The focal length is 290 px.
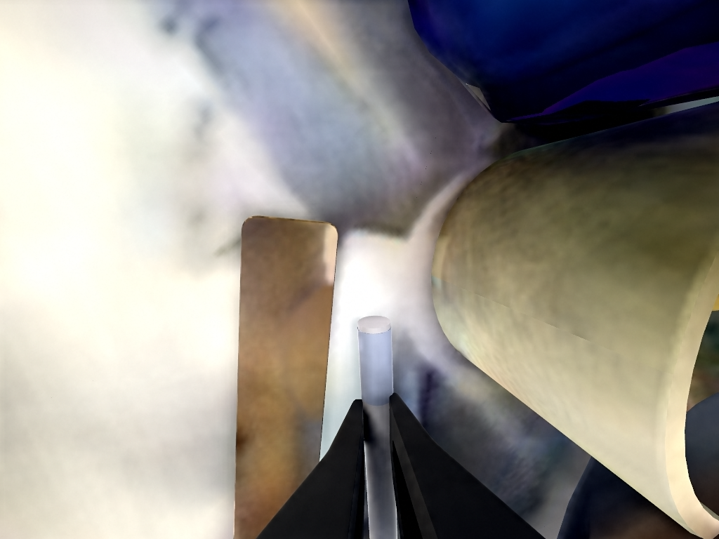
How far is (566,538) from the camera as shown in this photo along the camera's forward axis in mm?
80

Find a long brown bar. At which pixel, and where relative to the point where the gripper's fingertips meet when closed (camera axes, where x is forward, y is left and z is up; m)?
(271,373), offset (-0.017, 0.033, 0.020)

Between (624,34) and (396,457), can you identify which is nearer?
(624,34)

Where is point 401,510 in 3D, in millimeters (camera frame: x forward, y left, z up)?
(80, -11, -66)

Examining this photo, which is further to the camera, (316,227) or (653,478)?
(316,227)

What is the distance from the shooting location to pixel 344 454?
0.229 feet

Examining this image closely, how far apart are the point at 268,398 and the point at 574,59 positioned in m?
0.119

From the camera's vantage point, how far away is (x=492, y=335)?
0.077 metres

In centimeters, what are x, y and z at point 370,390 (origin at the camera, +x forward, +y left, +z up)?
(9.7, -0.4, -4.0)

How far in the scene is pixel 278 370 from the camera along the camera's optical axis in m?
0.089

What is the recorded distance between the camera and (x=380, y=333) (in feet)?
0.302

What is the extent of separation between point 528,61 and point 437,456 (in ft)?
0.311

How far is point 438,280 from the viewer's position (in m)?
0.100

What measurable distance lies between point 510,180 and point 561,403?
0.189ft

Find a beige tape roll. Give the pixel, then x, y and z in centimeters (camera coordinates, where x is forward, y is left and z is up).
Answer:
(592, 272), at (5.2, -4.1, -0.1)

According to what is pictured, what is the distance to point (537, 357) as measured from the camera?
0.063 metres

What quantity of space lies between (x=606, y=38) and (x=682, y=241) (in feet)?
0.163

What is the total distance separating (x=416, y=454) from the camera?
0.064 meters
